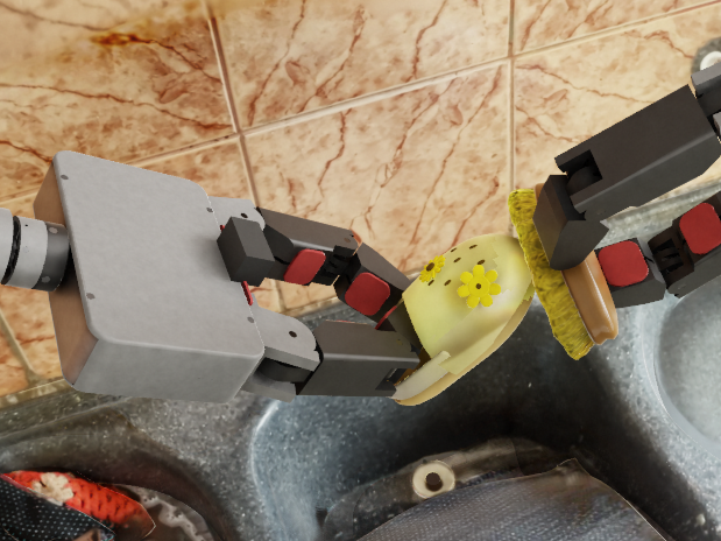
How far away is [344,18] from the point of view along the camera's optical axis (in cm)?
91.4

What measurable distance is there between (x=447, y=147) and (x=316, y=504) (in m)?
0.50

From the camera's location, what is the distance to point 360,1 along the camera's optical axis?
2.978 ft

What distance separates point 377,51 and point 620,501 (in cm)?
58.3

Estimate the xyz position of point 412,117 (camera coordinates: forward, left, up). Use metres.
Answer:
(1.028, -0.060, 0.176)

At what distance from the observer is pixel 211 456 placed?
3.563 feet

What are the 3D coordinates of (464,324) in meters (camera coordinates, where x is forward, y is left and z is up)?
(0.642, -0.074, -0.039)

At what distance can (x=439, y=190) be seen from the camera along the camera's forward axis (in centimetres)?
112.0

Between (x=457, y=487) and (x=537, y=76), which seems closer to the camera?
(x=537, y=76)

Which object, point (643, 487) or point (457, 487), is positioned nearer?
point (643, 487)

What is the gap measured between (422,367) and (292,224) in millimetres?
148

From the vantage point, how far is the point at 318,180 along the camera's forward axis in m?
1.05

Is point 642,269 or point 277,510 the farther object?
point 277,510

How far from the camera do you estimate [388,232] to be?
3.747ft

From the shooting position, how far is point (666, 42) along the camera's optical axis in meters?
1.07

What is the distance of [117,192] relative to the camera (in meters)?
0.59

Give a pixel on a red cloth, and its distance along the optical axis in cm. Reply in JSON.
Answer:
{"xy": [44, 479], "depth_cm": 112.9}

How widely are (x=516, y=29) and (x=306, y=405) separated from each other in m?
0.54
